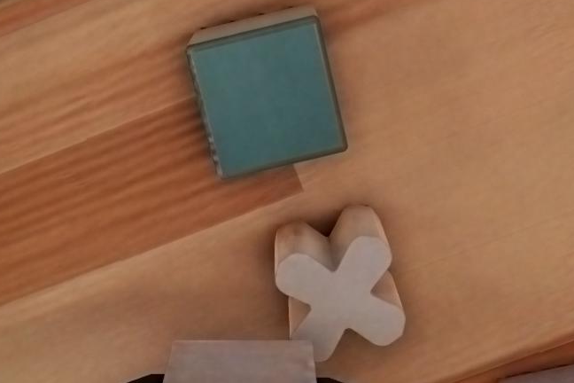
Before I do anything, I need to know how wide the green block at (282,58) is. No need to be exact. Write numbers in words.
three centimetres
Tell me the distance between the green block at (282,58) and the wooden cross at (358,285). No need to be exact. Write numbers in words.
five centimetres
